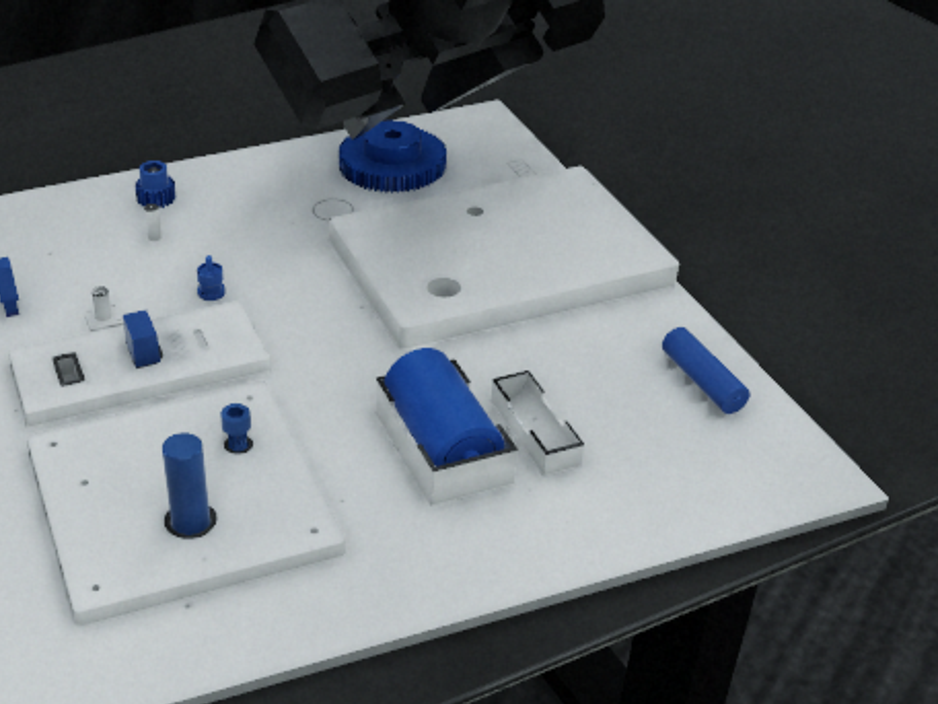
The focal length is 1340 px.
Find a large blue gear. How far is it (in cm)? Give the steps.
Pixel: (406, 149)
Opposite edges: (339, 156), (445, 156)
Span in the image = 445 - 339 = 106 px
Physical span ≈ 6.1 cm
Depth = focal length × physical span / span in the image = 1340 × 6.1 / 106 = 77.1 cm
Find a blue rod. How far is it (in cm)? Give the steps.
Pixel: (710, 365)
Opposite edges: (668, 333), (742, 407)
Span in the image = √((742 - 668)² + (407 - 333)²) = 105 px
Physical span ≈ 5.0 cm
Depth = focal length × physical span / span in the image = 1340 × 5.0 / 105 = 63.8 cm
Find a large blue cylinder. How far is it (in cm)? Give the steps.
Pixel: (420, 404)
Opposite edges: (409, 432), (470, 389)
Span in the image = √((470 - 409)² + (432 - 389)²) = 75 px
Physical span ≈ 3.2 cm
Depth = focal length × physical span / span in the image = 1340 × 3.2 / 75 = 57.2 cm
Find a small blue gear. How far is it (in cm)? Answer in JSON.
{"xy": [159, 192], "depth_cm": 75.0}
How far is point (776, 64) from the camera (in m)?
0.88
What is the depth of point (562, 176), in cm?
74.1
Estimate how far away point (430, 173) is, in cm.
76.2
